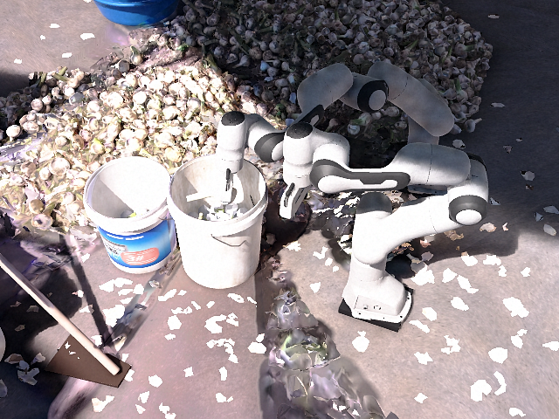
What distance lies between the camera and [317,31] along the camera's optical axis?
3.593 meters

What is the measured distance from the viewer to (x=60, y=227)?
2869 mm

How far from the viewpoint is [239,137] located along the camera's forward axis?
234.8cm

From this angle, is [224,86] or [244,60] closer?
[224,86]

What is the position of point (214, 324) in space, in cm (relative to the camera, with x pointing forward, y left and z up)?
(257.2, 21.1, -37.2)

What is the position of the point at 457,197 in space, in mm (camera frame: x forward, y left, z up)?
(2128, -476, 32)

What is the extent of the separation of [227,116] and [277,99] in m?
1.045

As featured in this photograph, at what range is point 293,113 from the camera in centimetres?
329.3

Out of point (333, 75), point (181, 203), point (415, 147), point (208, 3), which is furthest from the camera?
point (208, 3)

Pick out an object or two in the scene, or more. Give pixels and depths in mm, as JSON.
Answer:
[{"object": "white bucket", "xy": [117, 195], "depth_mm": 2751}]

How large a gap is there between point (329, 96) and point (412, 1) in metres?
1.416

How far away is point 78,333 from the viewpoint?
2.386 meters

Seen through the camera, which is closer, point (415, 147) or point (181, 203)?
point (415, 147)

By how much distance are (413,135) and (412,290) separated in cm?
57.1

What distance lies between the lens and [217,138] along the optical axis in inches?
93.30

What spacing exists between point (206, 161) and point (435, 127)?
2.560 ft

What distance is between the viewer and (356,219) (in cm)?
237.5

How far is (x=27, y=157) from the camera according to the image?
3063 mm
